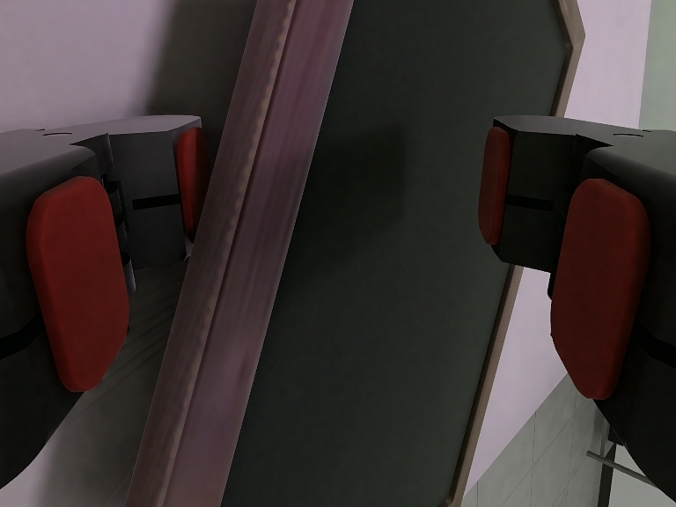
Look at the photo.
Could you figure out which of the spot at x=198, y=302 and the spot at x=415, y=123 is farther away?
spot at x=415, y=123
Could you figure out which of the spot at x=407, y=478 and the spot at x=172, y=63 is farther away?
spot at x=407, y=478
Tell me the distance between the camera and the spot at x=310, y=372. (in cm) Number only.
18.0
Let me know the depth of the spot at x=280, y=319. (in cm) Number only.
15.9
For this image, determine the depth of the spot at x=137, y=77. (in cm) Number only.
16.5
